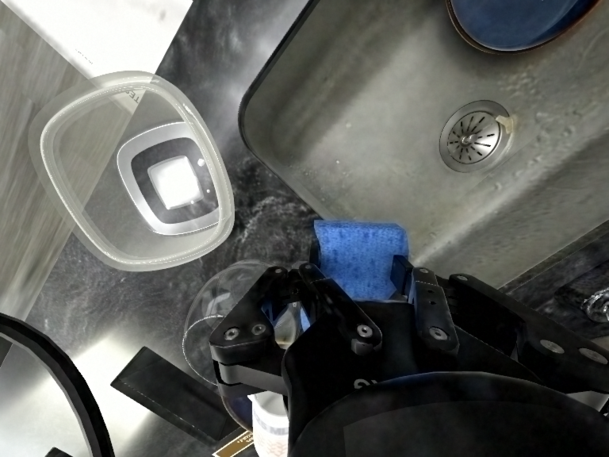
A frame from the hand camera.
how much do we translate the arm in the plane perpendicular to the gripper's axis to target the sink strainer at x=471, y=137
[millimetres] That's 238 mm to the right and 129 mm up.
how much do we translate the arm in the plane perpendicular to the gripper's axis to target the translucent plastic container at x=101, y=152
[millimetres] That's 277 mm to the left and 93 mm up.
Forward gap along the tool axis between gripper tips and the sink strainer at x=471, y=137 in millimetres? Around 221 mm forward.
